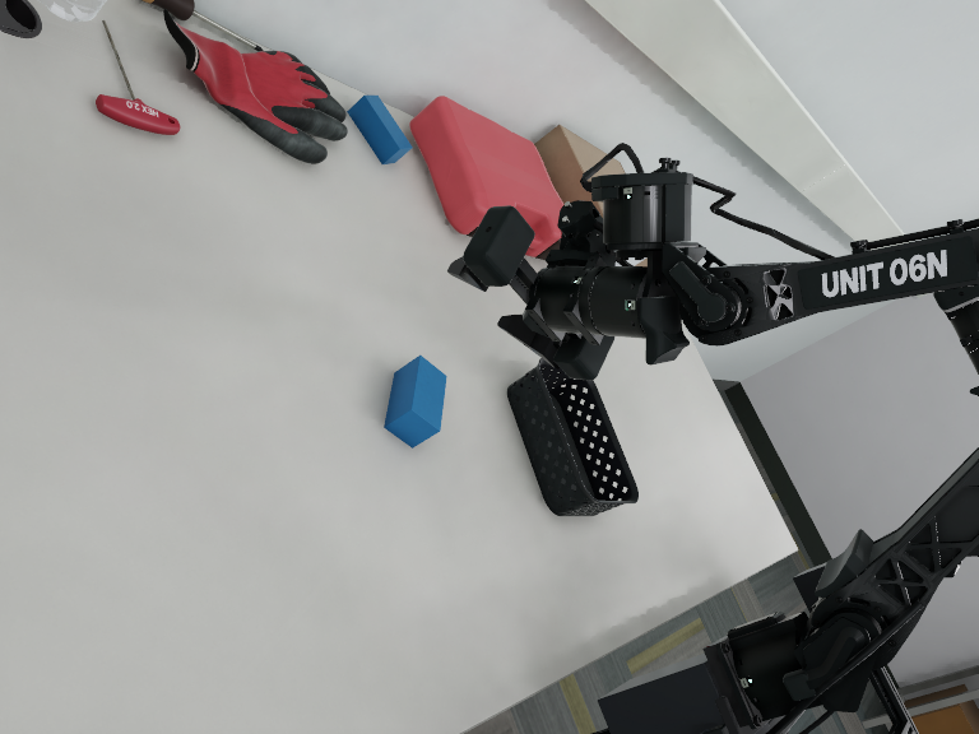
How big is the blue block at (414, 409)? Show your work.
Physical size ≈ 9.4 cm
Opposite edges: (408, 445), (425, 358)
Size in the image = √((425 − 408)² + (445 − 358)²) = 89 px
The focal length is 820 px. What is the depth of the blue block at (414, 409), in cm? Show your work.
Distance from the camera = focal length × physical size ÷ size in the image = 820 × 9.4 ÷ 89 = 86.6 cm
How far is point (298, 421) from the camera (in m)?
0.72
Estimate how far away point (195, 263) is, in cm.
72.0
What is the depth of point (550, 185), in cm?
133.7
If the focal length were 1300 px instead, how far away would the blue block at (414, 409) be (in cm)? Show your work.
Distance from the camera = focal length × physical size ÷ size in the image = 1300 × 9.4 ÷ 89 = 137.3 cm
